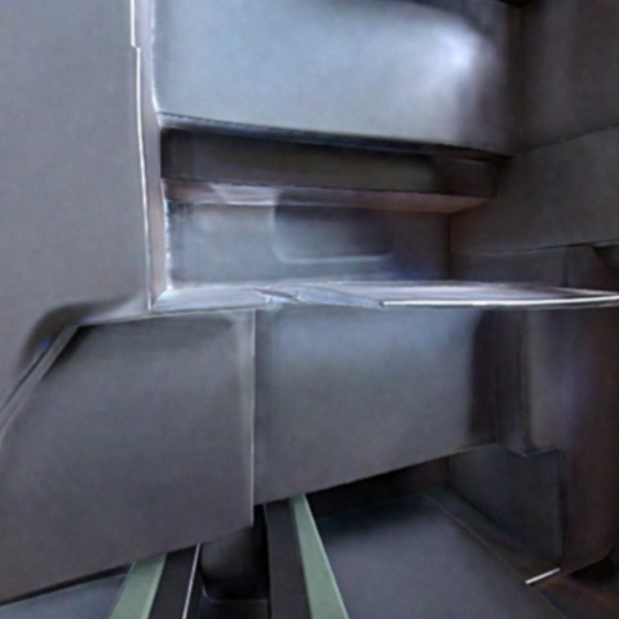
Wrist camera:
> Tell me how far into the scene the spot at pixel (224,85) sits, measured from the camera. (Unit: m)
Approx. 0.081 m
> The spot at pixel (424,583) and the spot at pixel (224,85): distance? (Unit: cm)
Approx. 17.5 cm
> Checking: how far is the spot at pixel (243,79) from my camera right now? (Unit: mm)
Approx. 84 mm
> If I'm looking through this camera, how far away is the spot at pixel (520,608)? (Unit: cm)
Approx. 12.7 cm
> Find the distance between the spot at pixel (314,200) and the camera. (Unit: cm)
Approx. 12.3 cm
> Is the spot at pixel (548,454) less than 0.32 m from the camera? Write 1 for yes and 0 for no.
1
